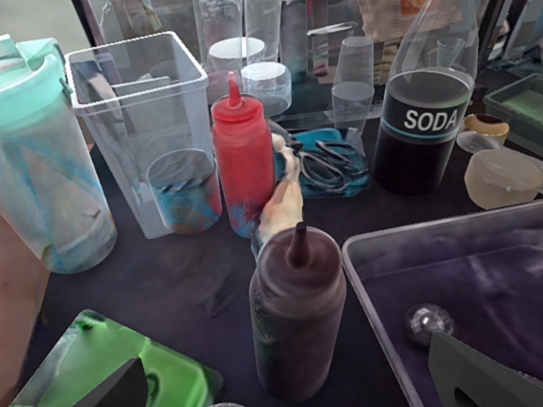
The distance from the camera to the mint-lidded container located at <23, 188> is 322 millimetres.
Between the brown squeeze bottle located at <311, 305> and the clear soda bottle located at <433, 120>, the greater distance from the camera belongs to the clear soda bottle.
Relative to the camera, the red squeeze bottle located at <243, 170> sits at a depth of 364 millimetres.
The vector from the red squeeze bottle located at <243, 170> to the mint-lidded container located at <23, 188> has a length of 208 millimetres.
Between point <441, 363> and point <193, 207>, the one that comes first in depth is point <441, 363>.
The estimated depth of point <76, 250> from the camera is 393 millimetres.
